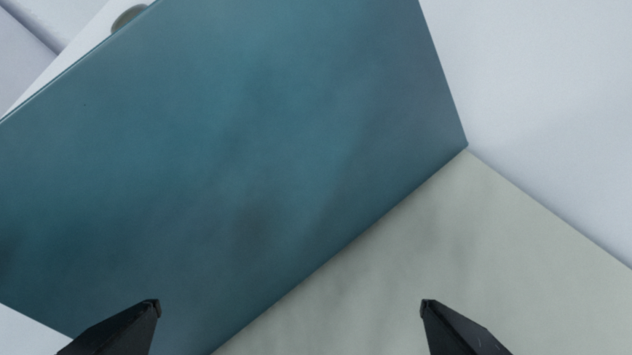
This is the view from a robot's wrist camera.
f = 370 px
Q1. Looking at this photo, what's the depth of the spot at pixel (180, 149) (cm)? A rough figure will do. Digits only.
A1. 15

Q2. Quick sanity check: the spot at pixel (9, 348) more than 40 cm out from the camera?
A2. no

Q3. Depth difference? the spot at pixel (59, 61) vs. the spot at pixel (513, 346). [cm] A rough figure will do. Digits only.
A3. 36

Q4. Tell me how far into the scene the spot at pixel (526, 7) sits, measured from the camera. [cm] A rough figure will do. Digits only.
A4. 27

